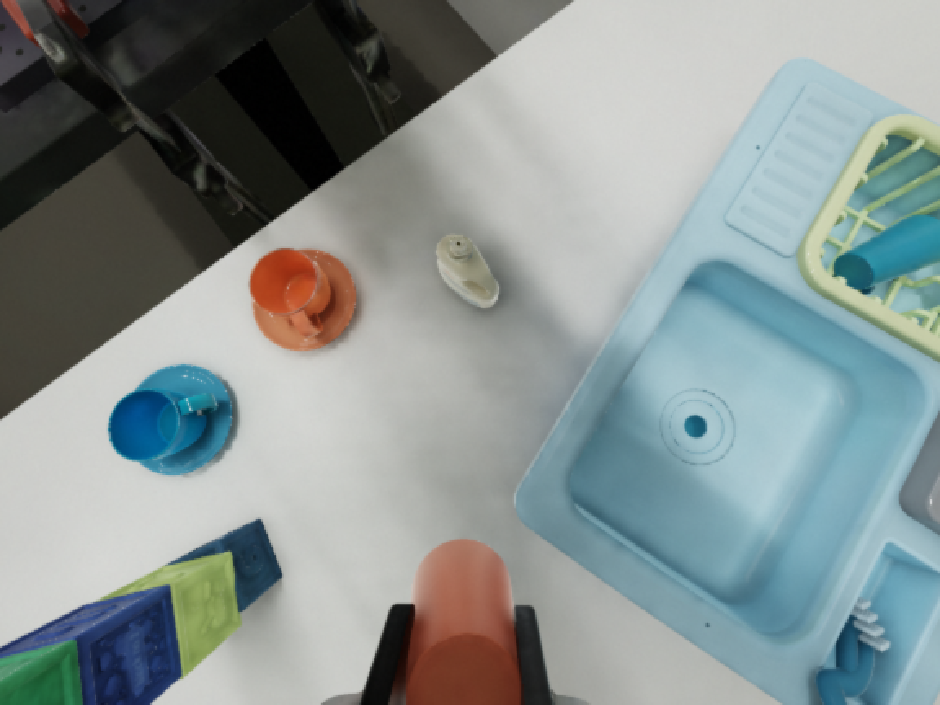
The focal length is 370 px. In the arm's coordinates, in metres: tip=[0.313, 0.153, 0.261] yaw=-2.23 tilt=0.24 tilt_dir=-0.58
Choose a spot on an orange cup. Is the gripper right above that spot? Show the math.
Orange cup: at (281, 291)
Spot straight below the gripper: (479, 483)
Error right in the picture ≈ -0.184 m
Error up in the picture ≈ 0.175 m
Picture right, in the arm's axes = (cos(yaw), sin(yaw)) = (cos(-2.23), sin(-2.23)) = (-0.612, -0.790)
Picture up, in the arm's axes = (-sin(yaw), cos(yaw)) = (0.790, -0.612)
Move = error right · picture right + error up · picture up = -0.184 · (-0.612, -0.790) + 0.175 · (0.790, -0.612) = (0.251, 0.038) m
Target = tip + move = (0.313, 0.153) + (0.251, 0.038) = (0.564, 0.191) m
Length of the move = √(0.251² + 0.038²) = 0.254 m
Lined up (within 0.02 m)? 0.254 ≥ 0.02, so no
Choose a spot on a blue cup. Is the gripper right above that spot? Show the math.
Blue cup: at (931, 242)
Spot straight below the gripper: (479, 483)
Error right in the picture ≈ 0.324 m
Error up in the picture ≈ 0.185 m
Picture right, in the arm's axes = (cos(yaw), sin(yaw)) = (cos(-2.23), sin(-2.23)) = (-0.612, -0.790)
Picture up, in the arm's axes = (-sin(yaw), cos(yaw)) = (0.790, -0.612)
Move = error right · picture right + error up · picture up = 0.324 · (-0.612, -0.790) + 0.185 · (0.790, -0.612) = (-0.052, -0.369) m
Target = tip + move = (0.313, 0.153) + (-0.052, -0.369) = (0.261, -0.216) m
Length of the move = √((-0.052)² + (-0.369)²) = 0.373 m
Lined up (within 0.02 m)? 0.373 ≥ 0.02, so no
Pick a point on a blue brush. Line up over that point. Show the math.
Blue brush: at (849, 642)
Spot straight below the gripper: (479, 483)
Error right in the picture ≈ 0.226 m
Error up in the picture ≈ -0.071 m
Picture right, in the arm's axes = (cos(yaw), sin(yaw)) = (cos(-2.23), sin(-2.23)) = (-0.612, -0.790)
Picture up, in the arm's axes = (-sin(yaw), cos(yaw)) = (0.790, -0.612)
Move = error right · picture right + error up · picture up = 0.226 · (-0.612, -0.790) + (-0.071) · (0.790, -0.612) = (-0.194, -0.135) m
Target = tip + move = (0.313, 0.153) + (-0.194, -0.135) = (0.119, 0.018) m
Length of the move = √((-0.194)² + (-0.135)²) = 0.236 m
Already lined up (within 0.02 m)? 0.236 ≥ 0.02, so no
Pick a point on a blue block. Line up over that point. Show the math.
Blue block: at (115, 673)
Spot straight below the gripper: (479, 483)
Error right in the picture ≈ -0.180 m
Error up in the picture ≈ -0.063 m
Picture right, in the arm's axes = (cos(yaw), sin(yaw)) = (cos(-2.23), sin(-2.23)) = (-0.612, -0.790)
Picture up, in the arm's axes = (-sin(yaw), cos(yaw)) = (0.790, -0.612)
Move = error right · picture right + error up · picture up = -0.180 · (-0.612, -0.790) + (-0.063) · (0.790, -0.612) = (0.060, 0.181) m
Target = tip + move = (0.313, 0.153) + (0.060, 0.181) = (0.373, 0.334) m
Length of the move = √(0.060² + 0.181²) = 0.191 m
Already lined up (within 0.02 m)? 0.191 ≥ 0.02, so no
